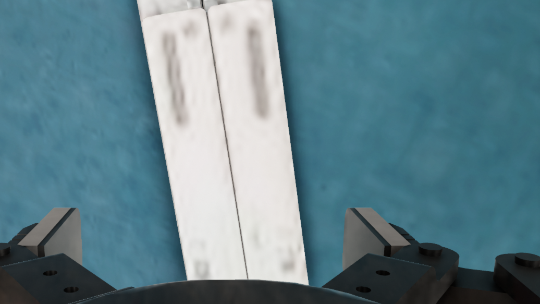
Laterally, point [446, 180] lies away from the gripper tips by 4.9 inches to the right.
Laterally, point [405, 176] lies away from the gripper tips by 4.0 inches to the right.
